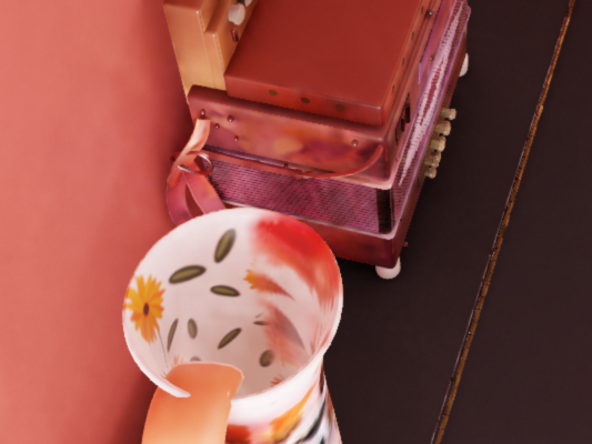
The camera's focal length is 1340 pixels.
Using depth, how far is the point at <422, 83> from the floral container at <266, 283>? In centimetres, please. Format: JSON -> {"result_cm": 31.1}
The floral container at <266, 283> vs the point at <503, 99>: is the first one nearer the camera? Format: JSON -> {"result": true}
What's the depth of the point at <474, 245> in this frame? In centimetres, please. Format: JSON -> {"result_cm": 115.4}
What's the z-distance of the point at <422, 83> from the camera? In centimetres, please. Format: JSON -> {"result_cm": 106.7}
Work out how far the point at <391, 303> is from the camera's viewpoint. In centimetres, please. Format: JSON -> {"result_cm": 112.8}
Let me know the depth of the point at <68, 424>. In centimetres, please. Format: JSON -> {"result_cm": 100.2}
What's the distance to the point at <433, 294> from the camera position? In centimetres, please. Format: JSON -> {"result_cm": 113.0}
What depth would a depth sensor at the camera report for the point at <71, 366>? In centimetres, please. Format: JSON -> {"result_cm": 98.5}
